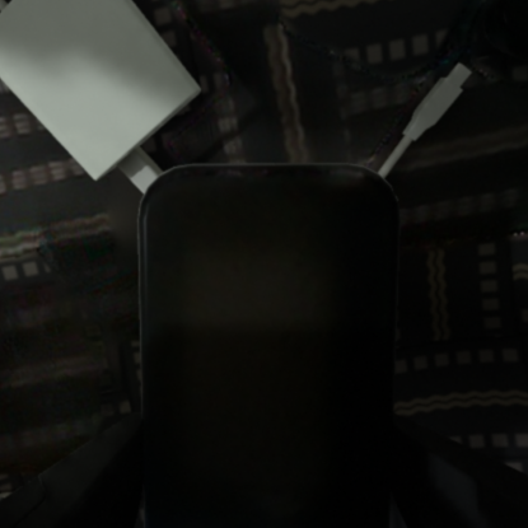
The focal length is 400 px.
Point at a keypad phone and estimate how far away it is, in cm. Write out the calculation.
Pixel: (253, 468)
Edges: (141, 362), (395, 362)
Size in the image = 395 - 141 = 254 px
Physical size: about 5.5 cm
Distance from the camera = focal length * physical size / size in the image = 400 * 5.5 / 254 = 8.7 cm
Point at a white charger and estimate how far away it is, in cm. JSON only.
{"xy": [64, 26], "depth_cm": 12.0}
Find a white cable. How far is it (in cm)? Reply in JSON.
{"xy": [421, 117], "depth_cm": 13.8}
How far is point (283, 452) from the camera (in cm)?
8.9
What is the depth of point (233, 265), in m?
0.086
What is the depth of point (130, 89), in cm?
12.5
